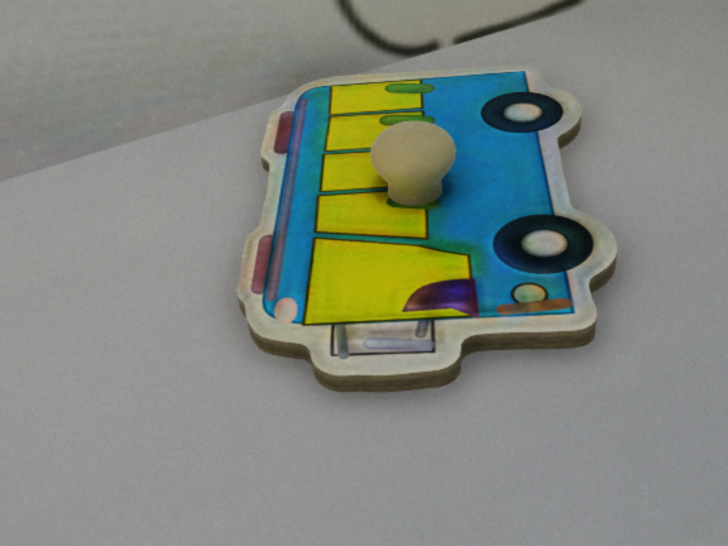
For this image, determine the depth of the surface at (588, 27). -> 8.3 in
what depth is the surface at (656, 142) at -> 6.8 in
Which object lies further away from the lens, the surface at (667, 158) or the surface at (402, 516)? -> the surface at (667, 158)
